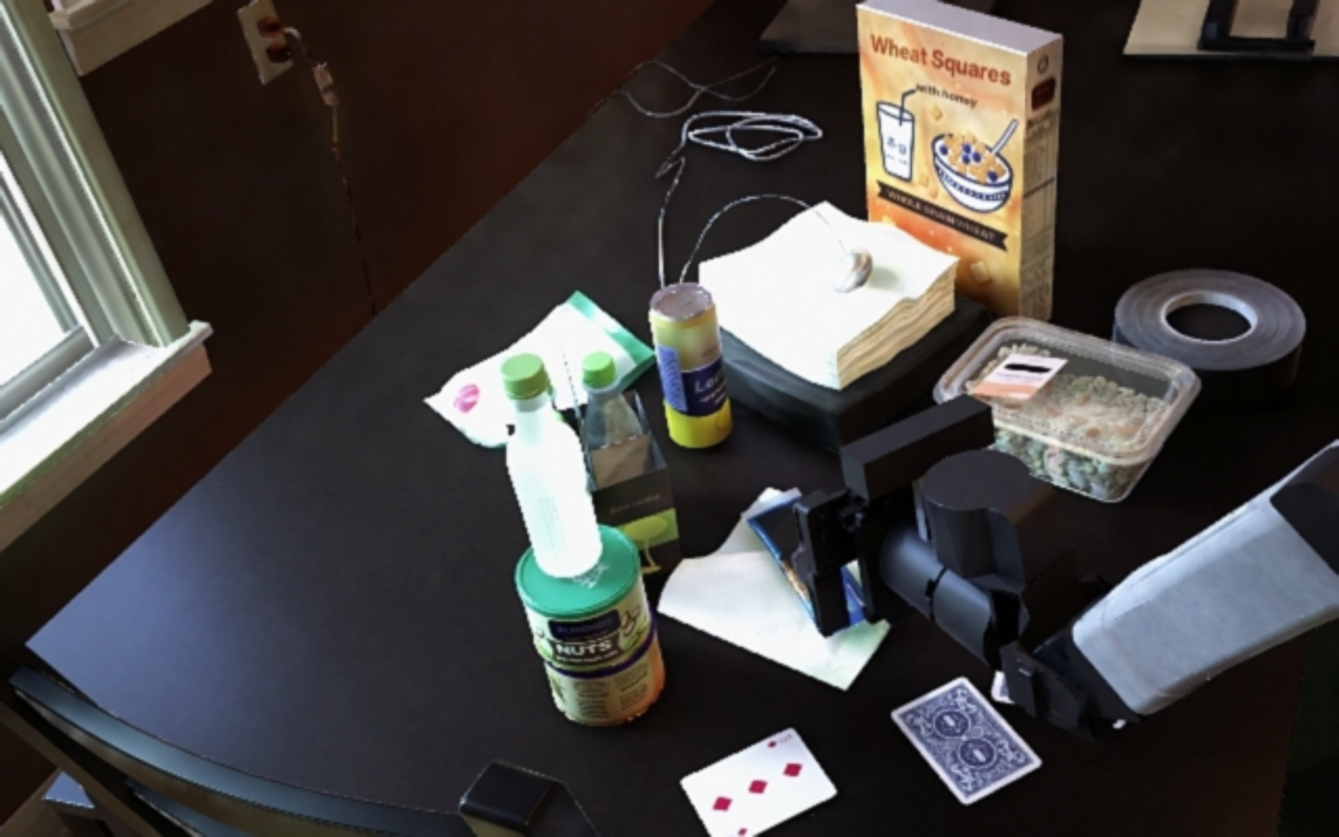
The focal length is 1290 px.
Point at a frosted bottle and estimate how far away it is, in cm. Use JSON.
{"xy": [561, 496], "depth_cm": 82.8}
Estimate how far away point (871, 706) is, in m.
0.914
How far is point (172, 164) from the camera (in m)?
1.811
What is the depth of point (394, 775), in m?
0.923
